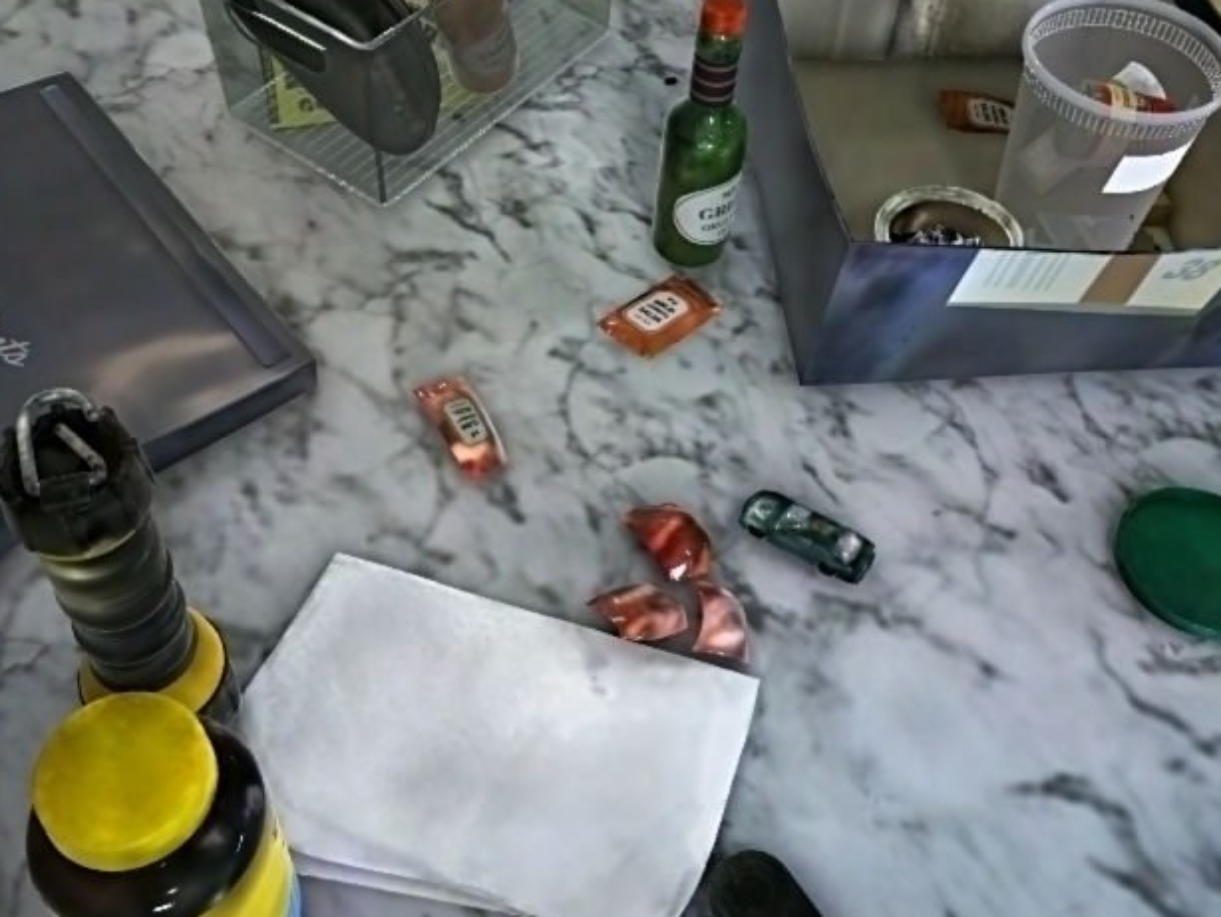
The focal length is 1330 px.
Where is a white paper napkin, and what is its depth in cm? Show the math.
Location: (577, 729)
Endpoints: (250, 683), (717, 827)
Span in pixels = √((717 − 250)² + (827 − 683)²) = 489 px
Physical span ≈ 22.6 cm
Distance from the camera = focal length × physical span ÷ span in pixels = 1330 × 22.6 ÷ 489 = 61.5 cm
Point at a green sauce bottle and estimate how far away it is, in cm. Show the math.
Location: (704, 164)
Endpoints: (662, 141), (745, 152)
Span in pixels = √((745 − 662)² + (152 − 141)²) = 84 px
Physical span ≈ 4.8 cm
Distance from the camera = focal length × physical span ÷ span in pixels = 1330 × 4.8 ÷ 84 = 76.0 cm
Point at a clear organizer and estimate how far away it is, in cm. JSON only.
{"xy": [452, 76], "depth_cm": 82.4}
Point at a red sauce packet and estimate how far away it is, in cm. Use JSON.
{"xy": [655, 315], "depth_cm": 79.2}
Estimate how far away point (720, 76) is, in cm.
72.6
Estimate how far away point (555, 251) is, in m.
0.829
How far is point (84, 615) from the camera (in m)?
0.509
